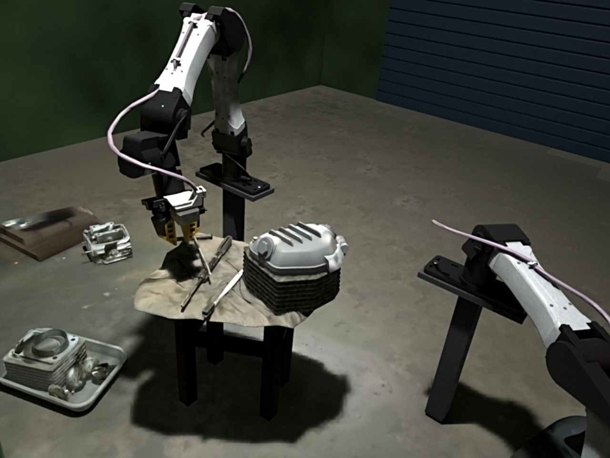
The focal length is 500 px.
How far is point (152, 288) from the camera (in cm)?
94.0
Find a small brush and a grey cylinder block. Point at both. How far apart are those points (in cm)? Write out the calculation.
Small brush: at (208, 307), depth ≈ 88.6 cm
Grey cylinder block: at (42, 346), depth ≈ 112.8 cm
Offset in the image plane ≈ 44.2 cm
Depth offset = 112.8 - 88.6 = 24.2 cm
Straight-line distance = sqrt(offset in the image plane^2 + depth offset^2) = sqrt(44.2^2 + 24.2^2) = 50.4 cm
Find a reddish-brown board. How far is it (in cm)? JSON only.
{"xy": [49, 226], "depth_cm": 164.2}
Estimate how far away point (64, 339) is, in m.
1.15
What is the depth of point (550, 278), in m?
0.78
